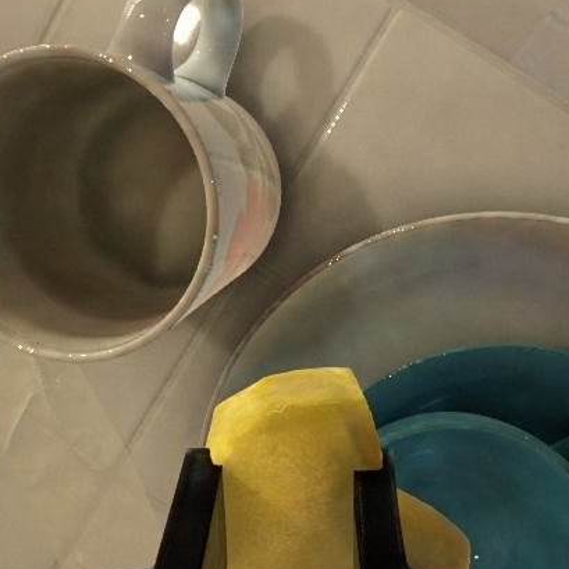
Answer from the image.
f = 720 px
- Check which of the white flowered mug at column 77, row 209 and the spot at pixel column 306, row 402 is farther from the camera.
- The white flowered mug at column 77, row 209.
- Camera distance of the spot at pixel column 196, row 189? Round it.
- 28cm.
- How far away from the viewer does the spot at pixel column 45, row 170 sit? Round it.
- 25cm.
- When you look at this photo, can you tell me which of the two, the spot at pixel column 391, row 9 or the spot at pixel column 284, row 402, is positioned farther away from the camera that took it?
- The spot at pixel column 391, row 9.
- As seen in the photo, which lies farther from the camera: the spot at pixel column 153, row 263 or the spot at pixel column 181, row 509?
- The spot at pixel column 153, row 263.
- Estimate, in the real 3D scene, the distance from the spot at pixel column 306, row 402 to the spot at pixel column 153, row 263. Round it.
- 17cm.
